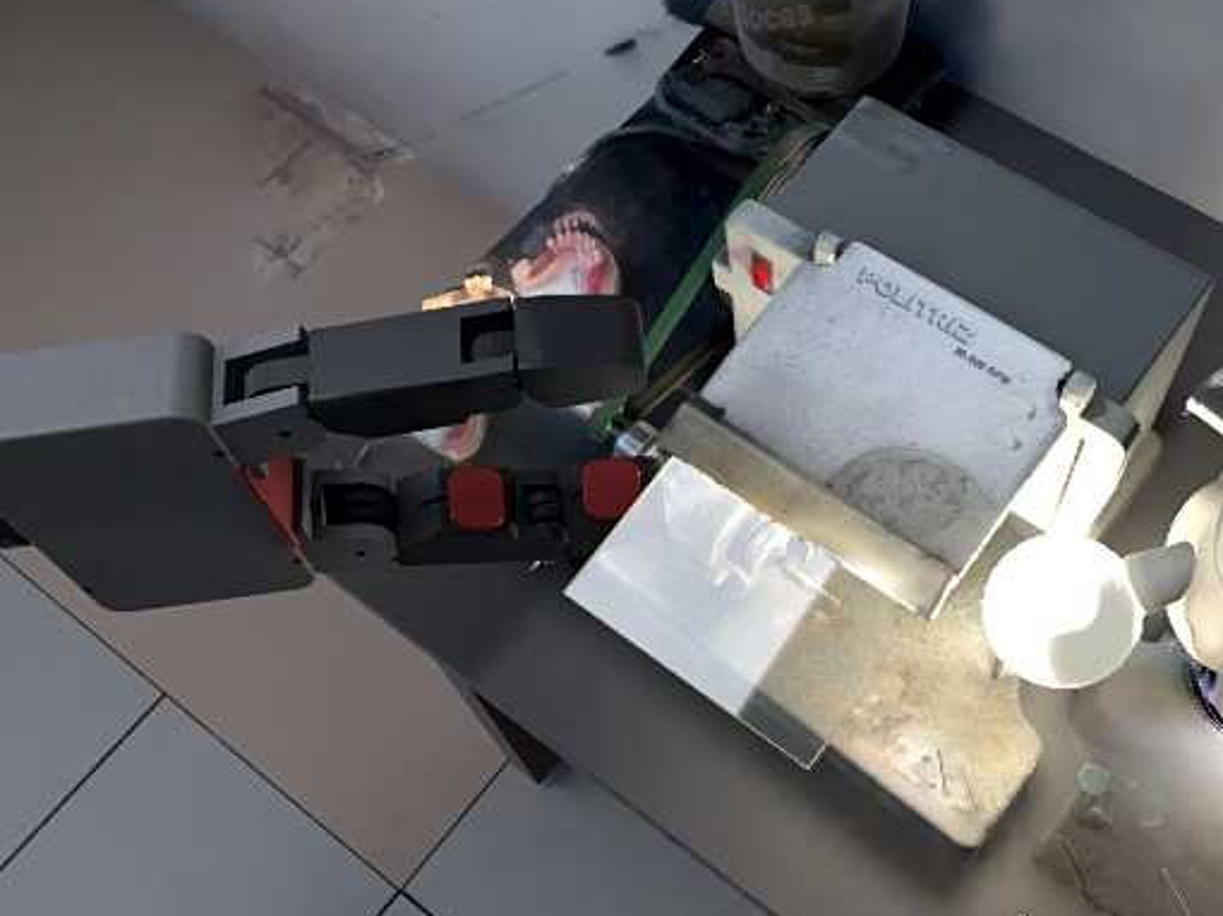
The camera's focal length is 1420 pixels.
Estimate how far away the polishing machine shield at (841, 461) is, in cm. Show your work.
Real span ≈ 24.1 cm
Edges: (684, 680), (960, 297)
Apparent span = √((960 − 684)² + (680 − 297)²) = 472 px
Distance from the camera = focal length × real span ÷ apparent span = 1420 × 24.1 ÷ 472 = 72.5 cm
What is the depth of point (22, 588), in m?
1.83
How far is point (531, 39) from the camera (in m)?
1.61
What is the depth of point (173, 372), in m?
0.60
